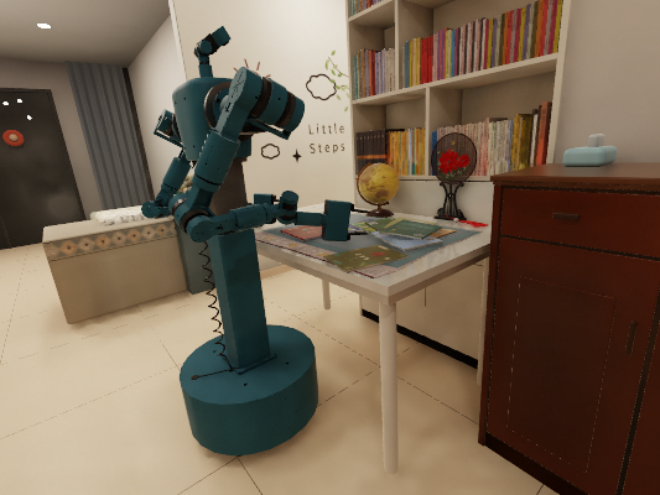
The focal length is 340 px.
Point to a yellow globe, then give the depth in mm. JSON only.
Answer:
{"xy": [372, 183], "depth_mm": 1692}

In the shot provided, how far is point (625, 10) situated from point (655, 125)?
355 millimetres

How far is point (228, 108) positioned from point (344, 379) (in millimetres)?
1355

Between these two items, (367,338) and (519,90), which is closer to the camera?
(519,90)

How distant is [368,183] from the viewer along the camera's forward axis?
67.04 inches

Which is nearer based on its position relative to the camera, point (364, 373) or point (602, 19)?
point (602, 19)

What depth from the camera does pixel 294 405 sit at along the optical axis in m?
1.28

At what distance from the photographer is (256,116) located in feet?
2.87

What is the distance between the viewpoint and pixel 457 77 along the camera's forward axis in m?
1.44

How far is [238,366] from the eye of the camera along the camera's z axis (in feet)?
4.47

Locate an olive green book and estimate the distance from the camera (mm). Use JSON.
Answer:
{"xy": [341, 259], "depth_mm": 1111}

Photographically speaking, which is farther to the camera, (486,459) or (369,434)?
(369,434)

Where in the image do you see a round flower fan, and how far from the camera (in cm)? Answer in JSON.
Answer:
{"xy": [457, 167], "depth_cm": 150.5}

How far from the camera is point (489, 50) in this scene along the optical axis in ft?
4.37

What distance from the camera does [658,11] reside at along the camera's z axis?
3.176 feet

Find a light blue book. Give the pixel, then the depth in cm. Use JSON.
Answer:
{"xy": [403, 246], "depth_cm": 117.7}

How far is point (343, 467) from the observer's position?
1.23 metres

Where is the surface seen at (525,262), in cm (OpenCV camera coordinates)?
(57.7, 4.6, 100.2)

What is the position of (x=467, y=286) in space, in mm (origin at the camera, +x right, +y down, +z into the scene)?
(658, 187, 1628)

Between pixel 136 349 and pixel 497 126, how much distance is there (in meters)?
2.30

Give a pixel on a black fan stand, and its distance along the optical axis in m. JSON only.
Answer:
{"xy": [460, 217], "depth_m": 1.537}

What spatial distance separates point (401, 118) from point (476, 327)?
49.72 inches
